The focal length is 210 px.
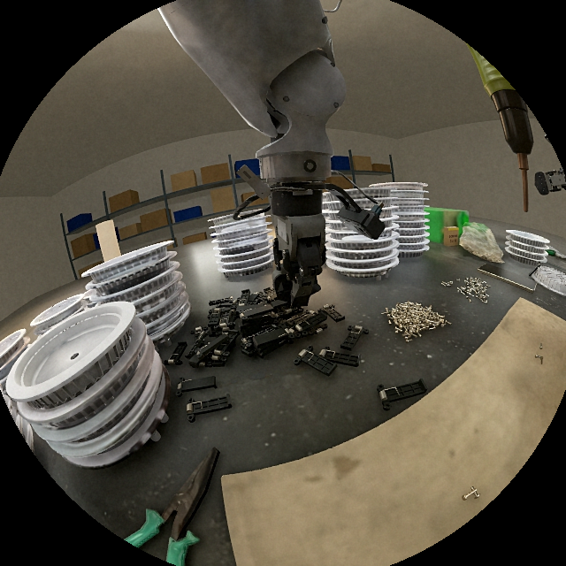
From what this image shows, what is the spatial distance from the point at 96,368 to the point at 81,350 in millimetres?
70

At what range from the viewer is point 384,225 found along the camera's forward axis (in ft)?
0.789

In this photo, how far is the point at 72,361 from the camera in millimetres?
112

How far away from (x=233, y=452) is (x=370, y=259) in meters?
0.387

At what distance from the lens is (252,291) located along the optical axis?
46.0 centimetres

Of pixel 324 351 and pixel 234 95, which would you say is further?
pixel 324 351

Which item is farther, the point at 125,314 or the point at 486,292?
the point at 486,292

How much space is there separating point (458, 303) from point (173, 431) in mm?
439

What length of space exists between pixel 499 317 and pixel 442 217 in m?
0.575

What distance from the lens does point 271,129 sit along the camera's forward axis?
0.512 ft

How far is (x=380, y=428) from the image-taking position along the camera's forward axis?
12.0 centimetres

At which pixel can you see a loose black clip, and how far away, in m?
(225, 401), 0.180 m

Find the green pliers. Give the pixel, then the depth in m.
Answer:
(197,483), 0.095 m

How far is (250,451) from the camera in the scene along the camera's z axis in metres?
0.131

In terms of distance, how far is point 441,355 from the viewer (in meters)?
0.184

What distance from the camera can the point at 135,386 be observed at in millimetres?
118

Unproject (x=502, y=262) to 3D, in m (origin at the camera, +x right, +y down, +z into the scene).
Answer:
(0.639, -0.060, 0.360)

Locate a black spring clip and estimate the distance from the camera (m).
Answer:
(332, 355), 0.225 m

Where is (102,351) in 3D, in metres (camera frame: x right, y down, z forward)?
(-0.121, 0.046, 0.097)

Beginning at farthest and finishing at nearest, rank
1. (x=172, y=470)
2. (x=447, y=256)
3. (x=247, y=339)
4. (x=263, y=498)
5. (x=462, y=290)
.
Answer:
1. (x=447, y=256)
2. (x=462, y=290)
3. (x=247, y=339)
4. (x=172, y=470)
5. (x=263, y=498)
